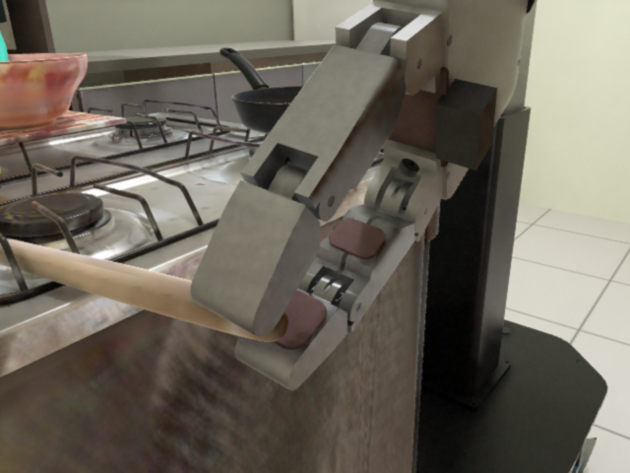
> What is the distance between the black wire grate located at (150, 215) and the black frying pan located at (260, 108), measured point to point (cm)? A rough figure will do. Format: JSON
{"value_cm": 19}
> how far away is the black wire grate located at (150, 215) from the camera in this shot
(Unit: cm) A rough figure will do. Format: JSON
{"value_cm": 34}
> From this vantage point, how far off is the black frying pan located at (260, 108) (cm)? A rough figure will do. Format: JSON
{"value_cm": 49}
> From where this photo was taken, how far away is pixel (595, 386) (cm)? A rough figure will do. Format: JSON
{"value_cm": 101}
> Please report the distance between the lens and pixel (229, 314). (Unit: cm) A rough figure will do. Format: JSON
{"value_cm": 21}
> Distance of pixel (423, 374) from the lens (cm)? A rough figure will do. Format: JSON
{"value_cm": 103}
